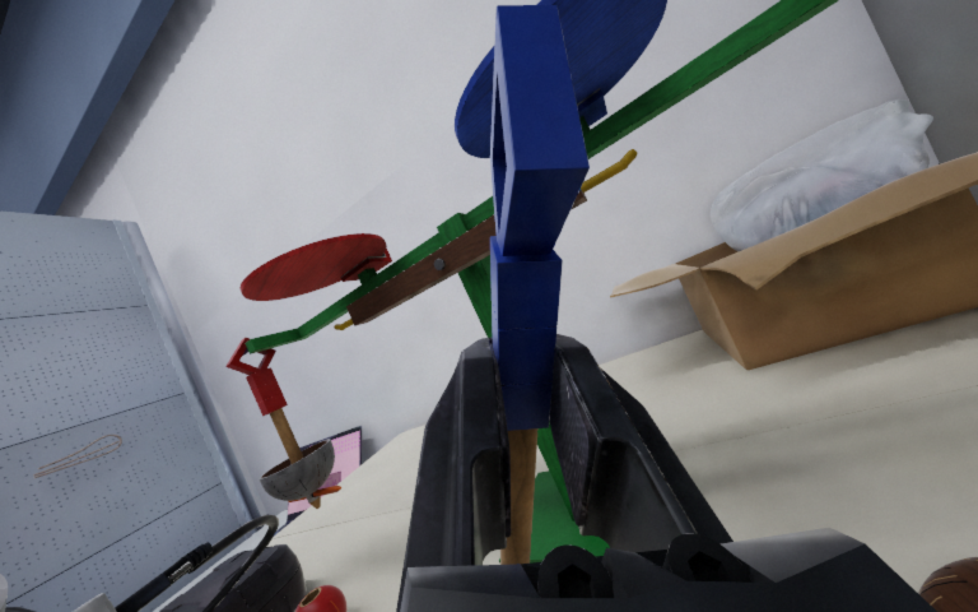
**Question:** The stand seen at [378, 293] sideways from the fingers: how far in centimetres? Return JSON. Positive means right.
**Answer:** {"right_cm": -9.3}

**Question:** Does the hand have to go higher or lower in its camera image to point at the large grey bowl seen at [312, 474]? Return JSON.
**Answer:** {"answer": "down"}

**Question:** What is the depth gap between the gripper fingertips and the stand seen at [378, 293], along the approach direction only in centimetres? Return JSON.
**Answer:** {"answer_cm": 17.0}

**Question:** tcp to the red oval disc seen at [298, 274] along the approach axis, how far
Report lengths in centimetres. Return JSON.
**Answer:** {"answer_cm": 18.9}

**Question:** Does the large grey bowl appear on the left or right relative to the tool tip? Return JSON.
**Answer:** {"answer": "left"}

